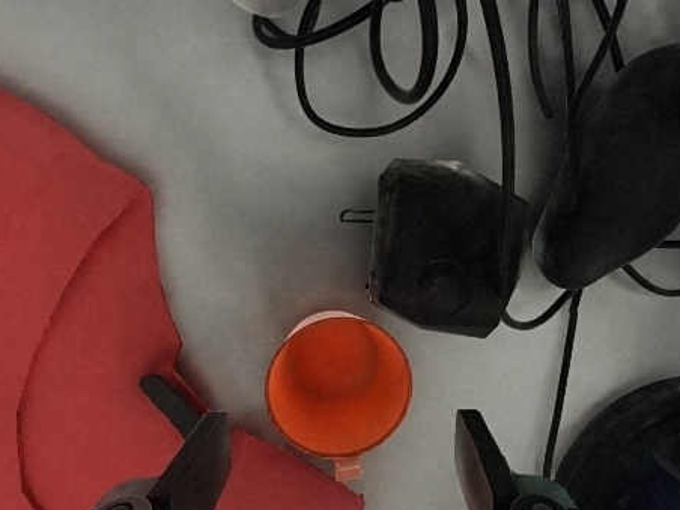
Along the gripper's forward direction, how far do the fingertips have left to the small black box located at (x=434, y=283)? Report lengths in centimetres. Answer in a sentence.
The axial distance from the jaws to the small black box located at (x=434, y=283) is 1.9 cm.
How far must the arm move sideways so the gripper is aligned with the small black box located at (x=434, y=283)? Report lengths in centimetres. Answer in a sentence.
Relative to the jaws, the side-to-side position of the small black box located at (x=434, y=283) is 3.2 cm right.
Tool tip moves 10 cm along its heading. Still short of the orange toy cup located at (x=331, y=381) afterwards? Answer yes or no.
No
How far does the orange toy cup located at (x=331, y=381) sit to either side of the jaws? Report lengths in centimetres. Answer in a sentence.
The sideways correction needed to align the end effector with the orange toy cup located at (x=331, y=381) is 1.0 cm left.
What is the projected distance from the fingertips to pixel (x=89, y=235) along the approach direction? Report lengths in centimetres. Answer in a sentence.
In the gripper's forward direction, the gap from the tips to pixel (x=89, y=235) measures 3.9 cm.
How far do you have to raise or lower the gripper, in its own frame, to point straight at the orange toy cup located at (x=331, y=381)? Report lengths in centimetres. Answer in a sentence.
In the end effector's frame, the vertical correction needed to align with the orange toy cup located at (x=331, y=381) is 1.3 cm down.
